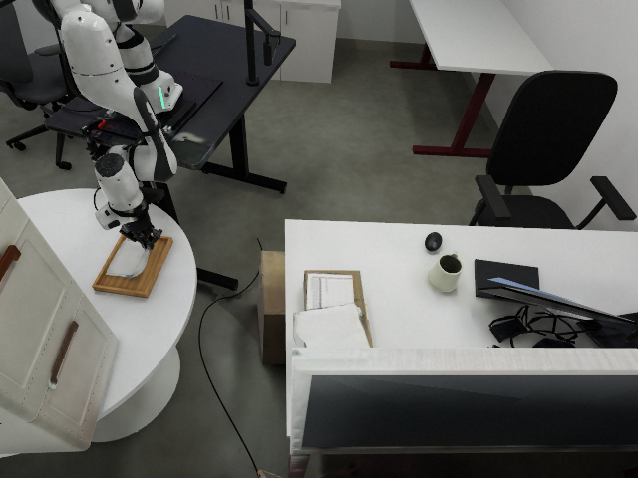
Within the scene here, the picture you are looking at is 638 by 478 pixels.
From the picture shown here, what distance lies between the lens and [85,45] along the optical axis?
2.748ft

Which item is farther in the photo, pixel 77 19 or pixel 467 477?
pixel 467 477

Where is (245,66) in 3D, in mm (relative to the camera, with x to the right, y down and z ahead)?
(-323, -762, 1742)

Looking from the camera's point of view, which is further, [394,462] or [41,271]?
[394,462]

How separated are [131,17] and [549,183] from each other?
1949 mm

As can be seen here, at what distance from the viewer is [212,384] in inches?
71.02

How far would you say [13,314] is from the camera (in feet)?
2.275

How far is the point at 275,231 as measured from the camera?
2411 millimetres

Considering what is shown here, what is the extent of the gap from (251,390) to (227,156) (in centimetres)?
166.0

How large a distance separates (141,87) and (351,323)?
1032mm

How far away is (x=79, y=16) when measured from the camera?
825 millimetres

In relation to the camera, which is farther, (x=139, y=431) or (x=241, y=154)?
(x=241, y=154)

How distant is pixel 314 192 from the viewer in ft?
8.692

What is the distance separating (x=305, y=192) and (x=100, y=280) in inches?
62.26

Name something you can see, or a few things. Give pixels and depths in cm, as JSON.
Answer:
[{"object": "cream jug", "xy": [447, 275], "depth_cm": 126.0}, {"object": "wooden tray", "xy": [158, 268], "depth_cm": 128.1}, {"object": "white folded towel", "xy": [130, 264], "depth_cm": 129.3}, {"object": "long carton", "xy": [356, 288], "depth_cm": 120.6}, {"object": "white paper", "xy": [324, 295], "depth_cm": 117.9}]

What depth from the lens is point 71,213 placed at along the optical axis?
1425 mm

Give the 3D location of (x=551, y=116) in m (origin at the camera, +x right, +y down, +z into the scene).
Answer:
(1.026, -0.543, 1.742)

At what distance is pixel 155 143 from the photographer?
1.020m
